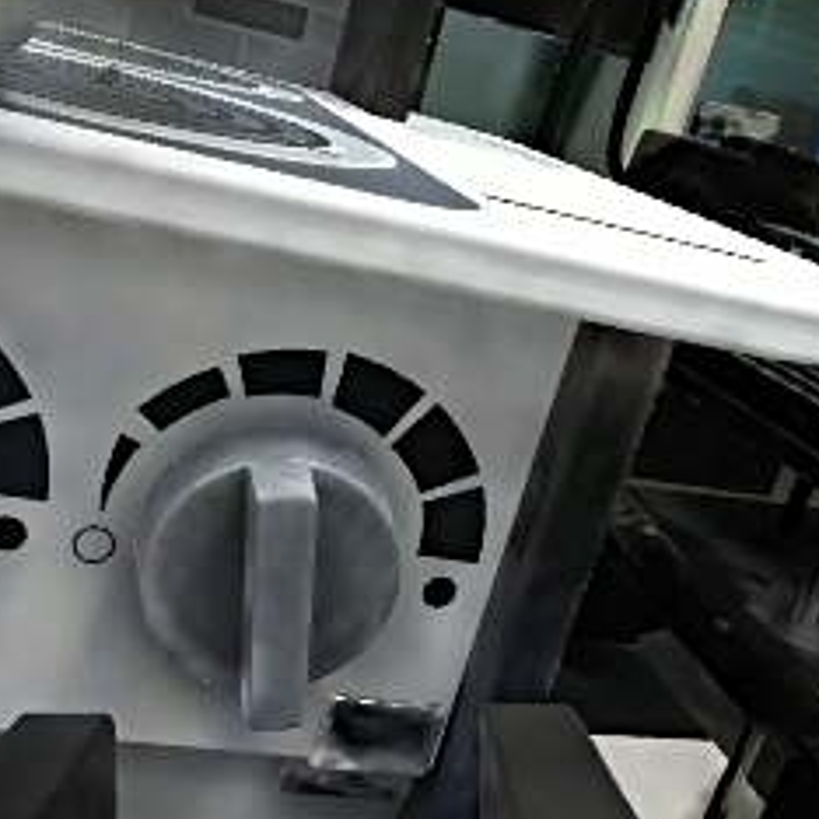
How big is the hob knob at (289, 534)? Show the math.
True span ≈ 4.1 cm
Edge pixels: (176, 661), (360, 456)
Span in the image = √((360 − 176)² + (661 − 456)²) = 275 px
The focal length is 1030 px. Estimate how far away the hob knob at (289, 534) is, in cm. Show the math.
Depth = focal length × true span ÷ span in the image = 1030 × 4.1 ÷ 275 = 15.4 cm
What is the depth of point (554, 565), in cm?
16.8
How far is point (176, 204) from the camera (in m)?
0.130
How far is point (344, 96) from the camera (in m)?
0.372
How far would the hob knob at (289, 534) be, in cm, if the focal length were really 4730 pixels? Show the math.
Depth = focal length × true span ÷ span in the image = 4730 × 4.1 ÷ 275 = 70.5 cm
